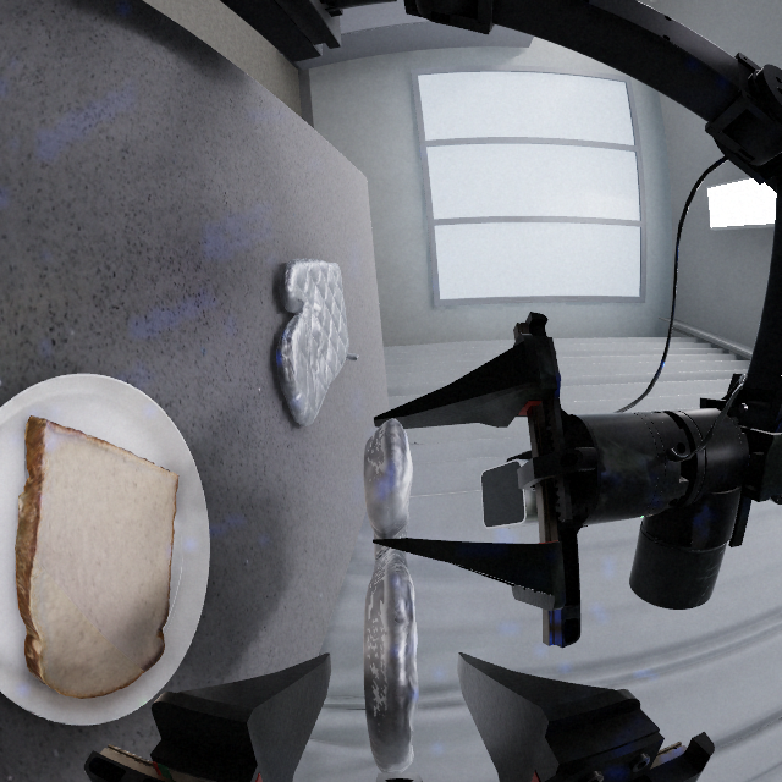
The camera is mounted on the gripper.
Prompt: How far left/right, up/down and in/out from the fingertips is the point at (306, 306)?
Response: 4.0 inches left, then 9.6 inches up, then 11.3 inches forward

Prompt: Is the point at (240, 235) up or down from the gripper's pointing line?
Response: Up

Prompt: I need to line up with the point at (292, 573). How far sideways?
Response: 4.6 inches left

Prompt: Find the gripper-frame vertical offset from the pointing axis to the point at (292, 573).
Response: 2.9 inches down

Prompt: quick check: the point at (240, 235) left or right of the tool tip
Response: Left

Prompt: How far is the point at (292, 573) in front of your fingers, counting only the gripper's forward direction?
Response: 11.1 inches

